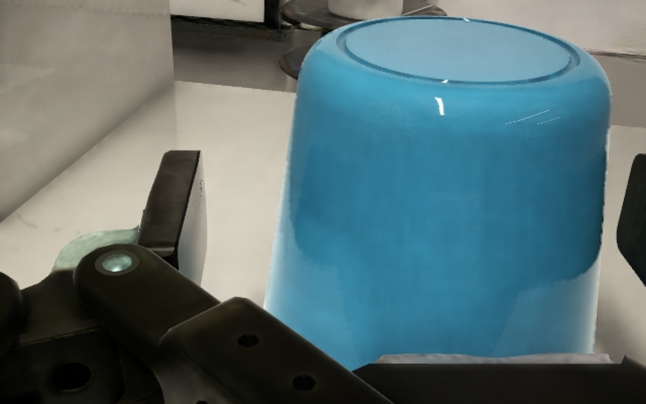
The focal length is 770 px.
hey which is further back, the spot at (30, 73) or the spot at (340, 185) -> the spot at (30, 73)
Check: the spot at (588, 400) nearer than 14 cm to camera? Write 1 for yes and 0 for no. -> 1
i need the depth for the spot at (5, 337) -> 9.7 cm
Tell me the distance between the camera and the spot at (450, 94). -> 12.0 cm
Measure the spot at (340, 185) to the spot at (506, 283), straight line. -> 3.2 cm
For this image, determine the depth of the spot at (506, 283). -> 12.8 cm
